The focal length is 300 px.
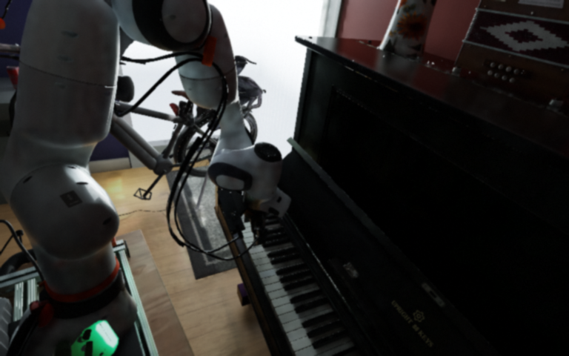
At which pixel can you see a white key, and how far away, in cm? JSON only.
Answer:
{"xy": [305, 343], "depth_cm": 71.1}

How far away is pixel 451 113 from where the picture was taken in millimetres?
531

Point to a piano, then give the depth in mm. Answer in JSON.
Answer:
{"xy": [405, 314], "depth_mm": 651}

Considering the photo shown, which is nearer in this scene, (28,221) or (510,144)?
(28,221)

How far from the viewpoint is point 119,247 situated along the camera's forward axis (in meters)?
0.846

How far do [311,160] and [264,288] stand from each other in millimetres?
415

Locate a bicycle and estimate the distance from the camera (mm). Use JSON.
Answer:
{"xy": [164, 162], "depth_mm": 2051}

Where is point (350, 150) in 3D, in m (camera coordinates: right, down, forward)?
(0.198, -0.084, 0.907)

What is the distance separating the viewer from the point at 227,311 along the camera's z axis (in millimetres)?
1557

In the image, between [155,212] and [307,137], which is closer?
[307,137]

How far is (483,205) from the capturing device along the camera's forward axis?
0.561m

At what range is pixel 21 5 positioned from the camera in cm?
172.5

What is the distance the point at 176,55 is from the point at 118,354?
0.582m

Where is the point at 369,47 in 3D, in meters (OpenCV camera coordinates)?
(0.273, -0.421, 0.969)

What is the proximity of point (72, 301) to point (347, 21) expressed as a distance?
1.453m

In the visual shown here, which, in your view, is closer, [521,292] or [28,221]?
[28,221]

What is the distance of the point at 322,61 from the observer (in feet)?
3.134

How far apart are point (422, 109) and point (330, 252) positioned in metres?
0.433

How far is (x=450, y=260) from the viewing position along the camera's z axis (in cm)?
64.1

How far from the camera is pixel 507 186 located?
50.8cm
